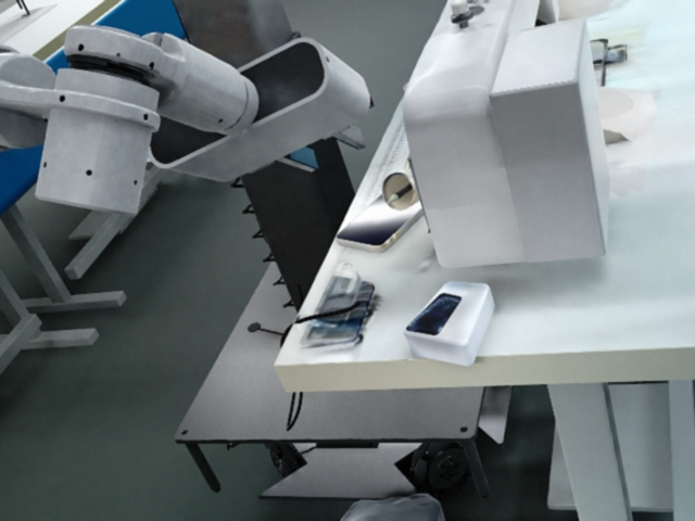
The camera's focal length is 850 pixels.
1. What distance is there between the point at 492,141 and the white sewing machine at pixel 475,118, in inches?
1.1 inches
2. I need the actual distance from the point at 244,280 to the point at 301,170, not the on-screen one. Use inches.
46.0 inches
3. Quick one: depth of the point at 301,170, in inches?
54.4 inches
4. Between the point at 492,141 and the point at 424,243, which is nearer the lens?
The point at 492,141
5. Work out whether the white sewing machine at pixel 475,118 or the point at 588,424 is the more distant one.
The point at 588,424
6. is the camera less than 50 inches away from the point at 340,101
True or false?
True
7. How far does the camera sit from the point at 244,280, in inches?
98.7 inches
